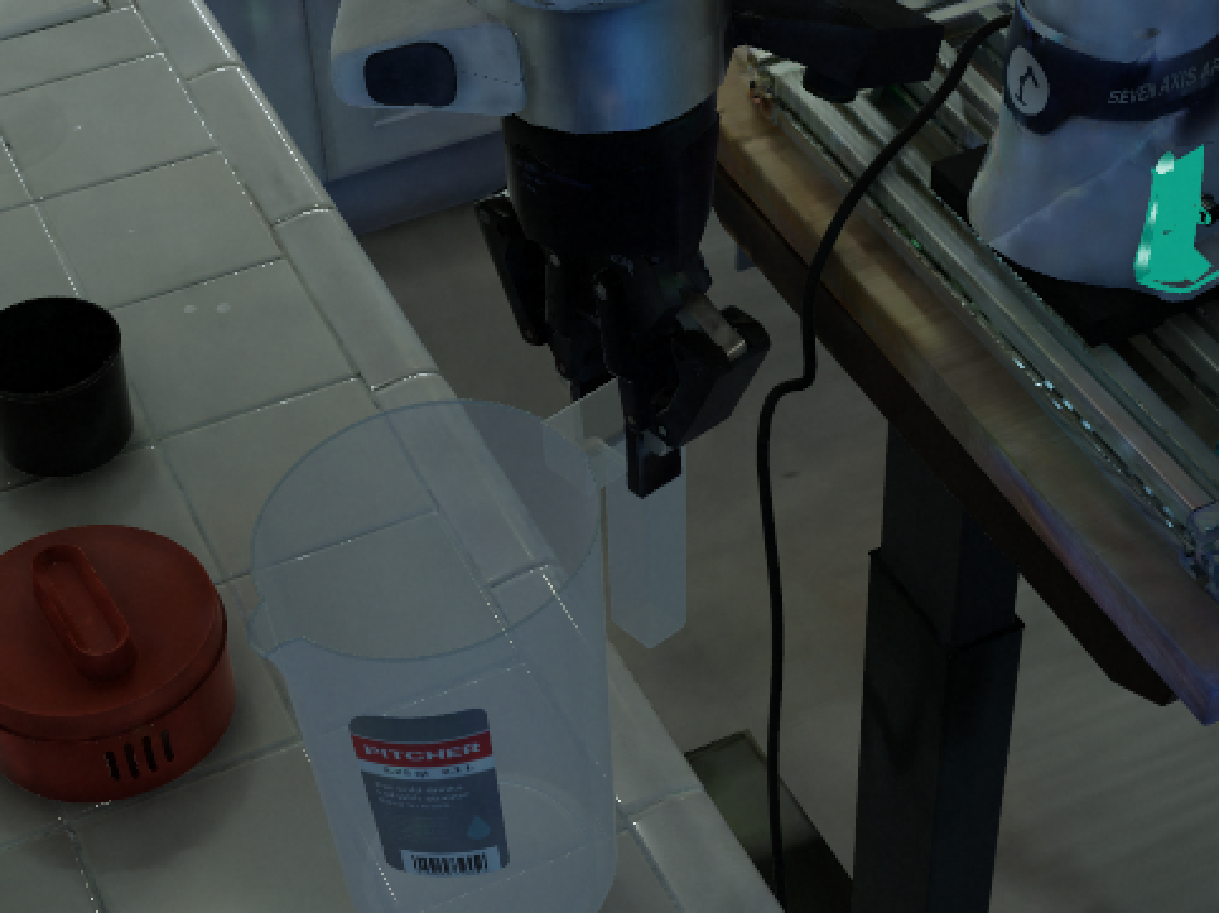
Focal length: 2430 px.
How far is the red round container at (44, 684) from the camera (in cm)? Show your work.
True size ≈ 13.2 cm
Opposite edges: (72, 527), (111, 801)
Apparent size = sqrt((111 - 72)^2 + (801 - 527)^2) = 277 px
Distance from the camera = focal length * true size / apparent size = 2430 * 13.2 / 277 = 115.8 cm
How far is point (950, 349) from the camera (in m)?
1.41
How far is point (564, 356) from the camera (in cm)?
90.5
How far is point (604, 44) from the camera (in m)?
0.75
